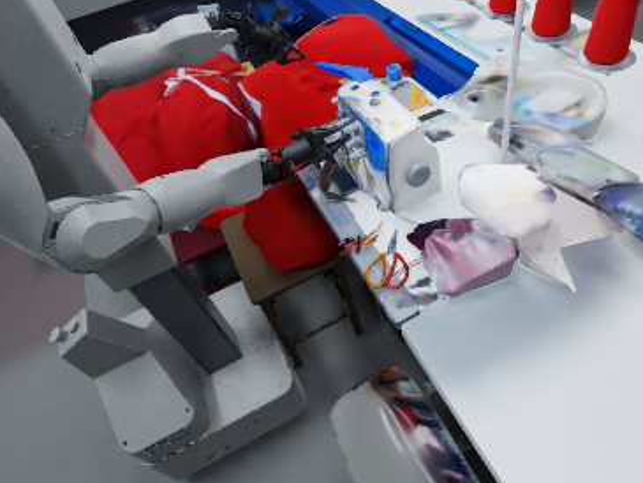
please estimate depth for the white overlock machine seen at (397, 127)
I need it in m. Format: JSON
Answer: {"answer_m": 1.00}
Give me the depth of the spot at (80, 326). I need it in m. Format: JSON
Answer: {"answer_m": 1.26}
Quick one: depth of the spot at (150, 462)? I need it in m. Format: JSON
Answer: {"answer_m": 1.42}
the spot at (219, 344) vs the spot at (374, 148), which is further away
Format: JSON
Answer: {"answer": "spot at (219, 344)"}
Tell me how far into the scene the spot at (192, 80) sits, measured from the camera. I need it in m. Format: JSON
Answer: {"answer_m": 1.73}
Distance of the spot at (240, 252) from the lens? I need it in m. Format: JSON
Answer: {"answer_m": 1.51}
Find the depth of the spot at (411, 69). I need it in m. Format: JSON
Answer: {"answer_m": 1.55}
